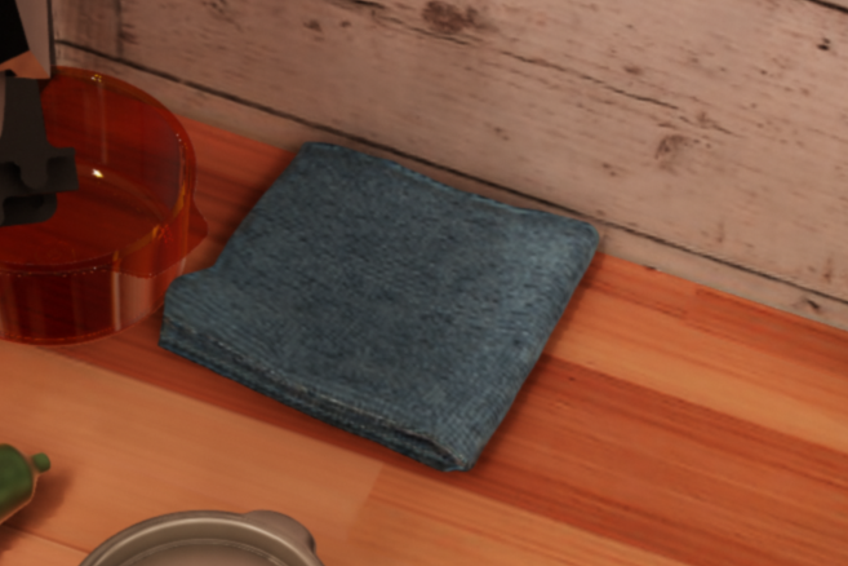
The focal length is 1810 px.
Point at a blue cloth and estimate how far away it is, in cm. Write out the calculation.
Position in the image: (337, 273)
Edges: (235, 230), (539, 357)
Span in pixels = √((539 − 235)² + (357 − 230)²) = 329 px
True span ≈ 10.2 cm
Depth = focal length × true span ÷ span in pixels = 1810 × 10.2 ÷ 329 = 56.1 cm
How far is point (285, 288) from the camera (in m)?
0.54
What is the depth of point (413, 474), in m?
0.52
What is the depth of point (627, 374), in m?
0.56
